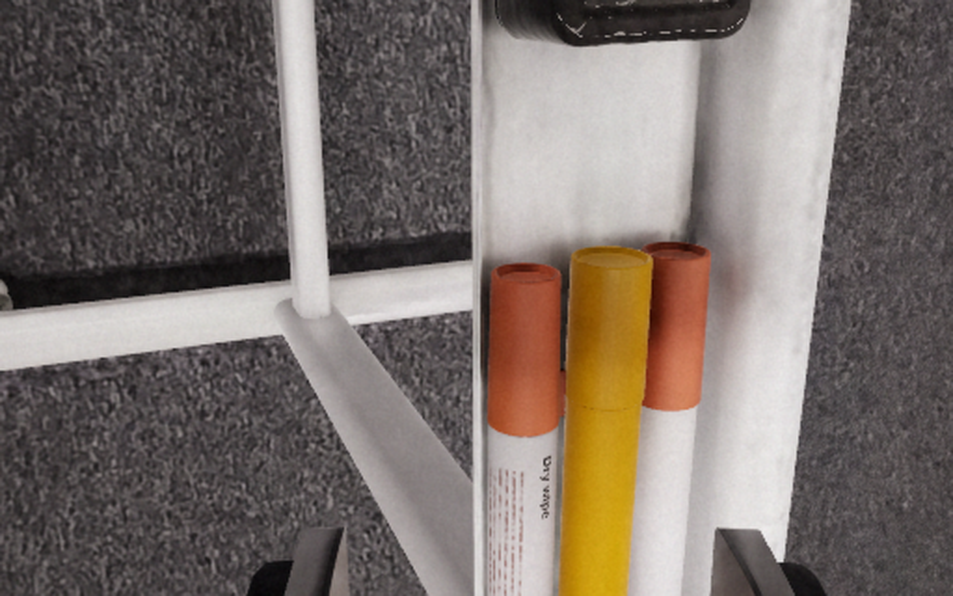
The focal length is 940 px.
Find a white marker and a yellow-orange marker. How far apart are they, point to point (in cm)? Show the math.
White marker: pixel (529, 528), depth ~ 24.6 cm
Yellow-orange marker: pixel (600, 529), depth ~ 25.2 cm
Offset across the image ~ 1.9 cm
Depth offset = 25.2 - 24.6 = 0.6 cm
Straight-line distance = sqrt(offset across the image**2 + depth offset**2) = sqrt(1.9**2 + 0.6**2) = 2.0 cm
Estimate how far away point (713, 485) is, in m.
0.272
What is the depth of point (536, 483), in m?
0.242
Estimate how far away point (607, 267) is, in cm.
22.9
